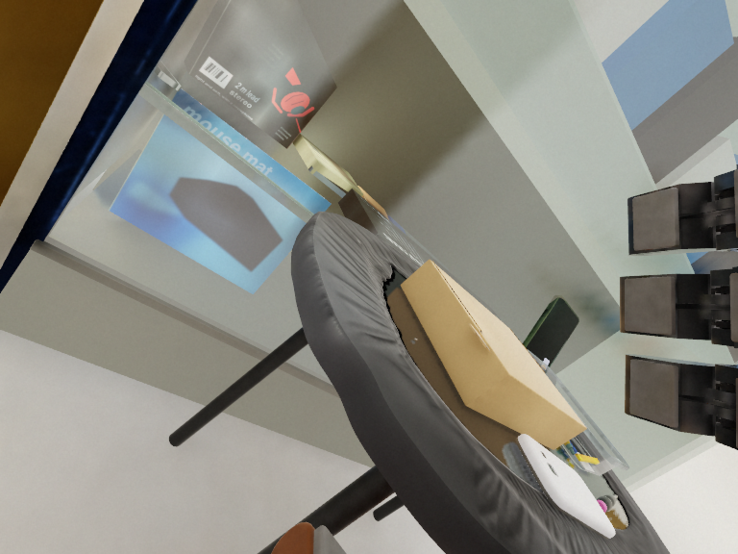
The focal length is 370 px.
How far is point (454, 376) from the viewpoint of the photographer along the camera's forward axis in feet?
1.059

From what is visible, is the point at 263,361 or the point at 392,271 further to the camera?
the point at 263,361

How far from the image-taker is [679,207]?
0.536ft

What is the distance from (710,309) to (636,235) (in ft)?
0.141

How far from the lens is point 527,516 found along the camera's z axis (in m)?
0.235

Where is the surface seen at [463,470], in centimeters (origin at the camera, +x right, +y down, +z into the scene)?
(5.4, 11.1, 21.4)

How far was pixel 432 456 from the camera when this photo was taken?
0.200 metres

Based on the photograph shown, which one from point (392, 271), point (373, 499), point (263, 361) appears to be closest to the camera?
point (373, 499)

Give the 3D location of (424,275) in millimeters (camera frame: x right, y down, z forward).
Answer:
(59, -2, 402)

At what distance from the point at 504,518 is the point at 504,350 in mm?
169

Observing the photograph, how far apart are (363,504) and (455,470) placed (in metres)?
0.089

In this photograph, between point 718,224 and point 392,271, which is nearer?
point 718,224

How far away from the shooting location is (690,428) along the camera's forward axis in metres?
0.158

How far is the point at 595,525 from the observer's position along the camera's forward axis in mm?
316

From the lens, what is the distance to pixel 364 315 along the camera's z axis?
0.875 ft

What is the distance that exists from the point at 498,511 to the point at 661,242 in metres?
0.165

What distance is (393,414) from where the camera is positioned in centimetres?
20.0
